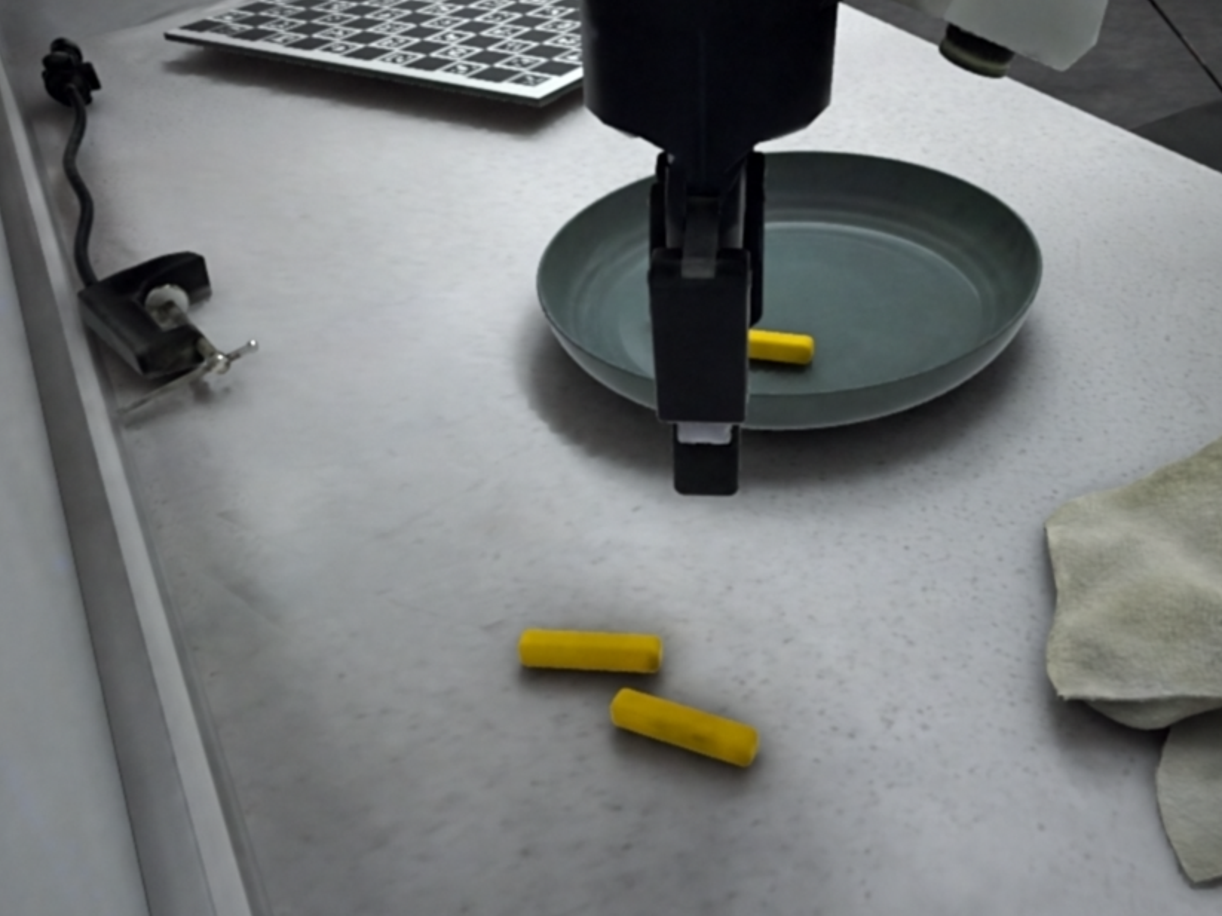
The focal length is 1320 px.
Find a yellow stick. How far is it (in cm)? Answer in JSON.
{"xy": [706, 726], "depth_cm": 44.6}
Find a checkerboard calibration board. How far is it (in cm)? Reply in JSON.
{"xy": [428, 24], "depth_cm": 105.7}
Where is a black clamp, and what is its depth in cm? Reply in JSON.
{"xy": [138, 290], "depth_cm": 71.1}
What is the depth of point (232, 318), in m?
0.726
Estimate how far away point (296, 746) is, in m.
0.469
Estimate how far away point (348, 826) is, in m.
0.438
